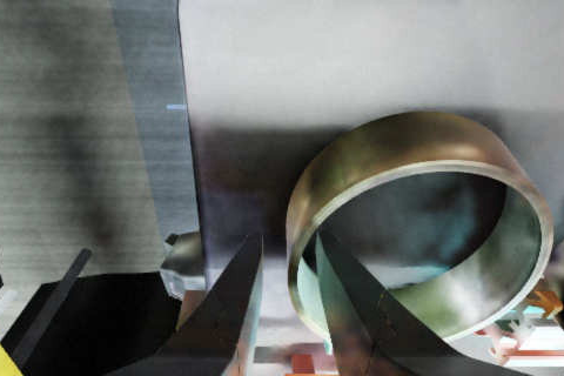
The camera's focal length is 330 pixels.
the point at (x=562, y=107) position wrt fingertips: Right: 8 cm / up: 5 cm / forward: 1 cm.
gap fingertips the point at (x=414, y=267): 6 cm.
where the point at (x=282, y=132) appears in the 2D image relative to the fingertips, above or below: Above.
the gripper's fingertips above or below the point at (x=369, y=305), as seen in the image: Above.
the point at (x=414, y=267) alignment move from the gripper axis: Right: 5 cm / down: 2 cm.
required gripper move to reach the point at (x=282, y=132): Left: 0 cm / up: 4 cm / forward: 1 cm.
